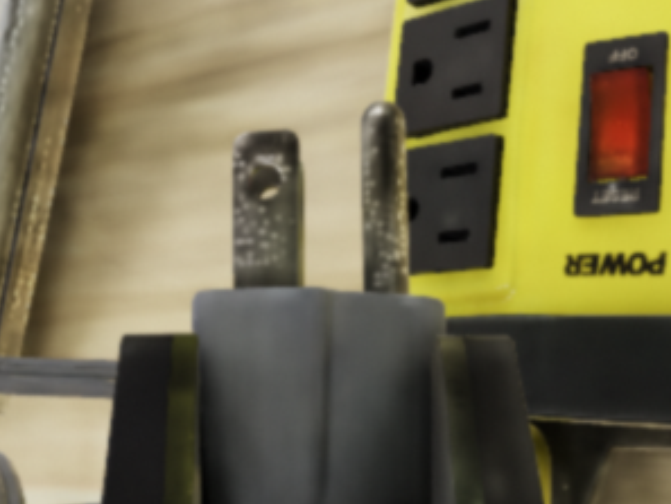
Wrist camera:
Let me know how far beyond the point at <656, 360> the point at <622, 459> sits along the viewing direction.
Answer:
about 51 mm
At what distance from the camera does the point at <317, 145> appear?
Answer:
about 321 mm
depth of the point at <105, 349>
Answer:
about 350 mm
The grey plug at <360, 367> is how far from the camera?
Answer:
about 116 mm
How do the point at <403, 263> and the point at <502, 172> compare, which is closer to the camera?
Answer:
the point at <403, 263>
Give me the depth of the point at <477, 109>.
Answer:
about 236 mm
